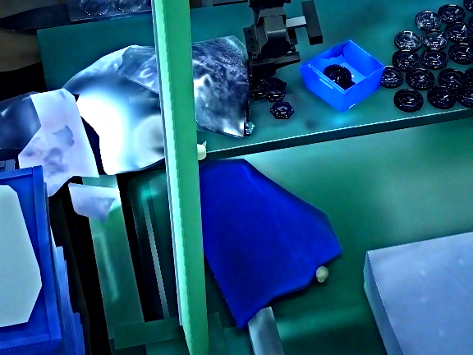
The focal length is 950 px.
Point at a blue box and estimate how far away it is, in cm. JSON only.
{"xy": [367, 66], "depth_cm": 199.9}
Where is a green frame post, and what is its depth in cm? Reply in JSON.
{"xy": [170, 43], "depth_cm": 103.8}
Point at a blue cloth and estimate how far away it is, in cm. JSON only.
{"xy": [254, 261], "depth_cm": 171.8}
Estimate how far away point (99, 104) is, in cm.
185.5
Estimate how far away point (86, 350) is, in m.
2.34
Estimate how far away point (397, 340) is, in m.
1.52
